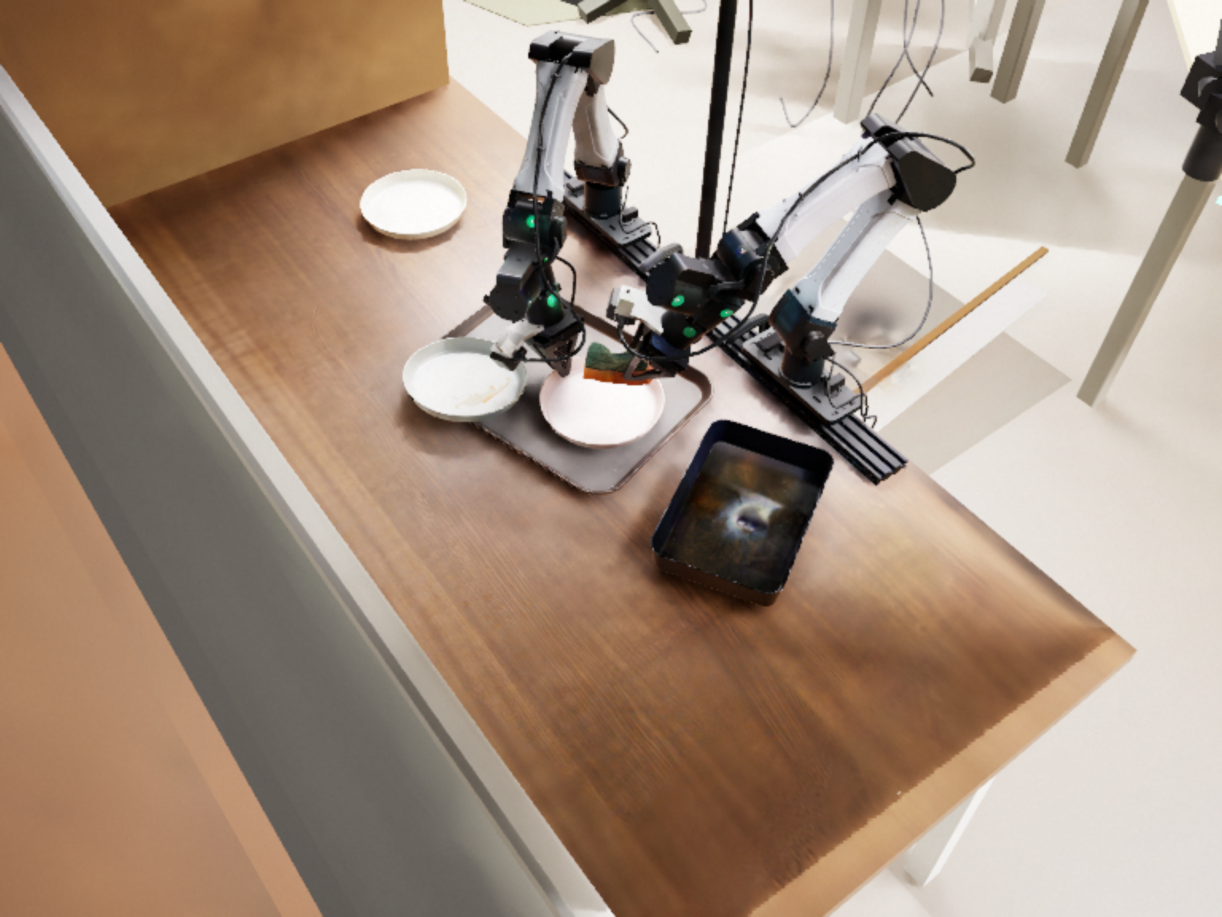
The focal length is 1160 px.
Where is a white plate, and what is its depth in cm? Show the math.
Position in the image: (411, 206)
Edges: (359, 205), (466, 205)
Apparent size = 466 - 359 = 107 px
Actual size: about 18.6 cm
Depth = focal length * actual size / apparent size = 1160 * 18.6 / 107 = 201.6 cm
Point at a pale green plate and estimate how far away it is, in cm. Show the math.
Position in the image: (452, 389)
Edges: (402, 379), (526, 379)
Apparent size = 526 - 402 = 124 px
Actual size: about 18.5 cm
Depth = focal length * actual size / apparent size = 1160 * 18.5 / 124 = 173.1 cm
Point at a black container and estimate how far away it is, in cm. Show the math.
Position in the image: (747, 489)
Edges: (679, 484), (804, 535)
Apparent size = sqrt((804 - 679)^2 + (535 - 484)^2) = 135 px
Actual size: about 18.5 cm
Depth = focal length * actual size / apparent size = 1160 * 18.5 / 135 = 159.0 cm
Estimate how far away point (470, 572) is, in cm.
153.9
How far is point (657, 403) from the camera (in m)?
1.731
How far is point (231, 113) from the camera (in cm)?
207.3
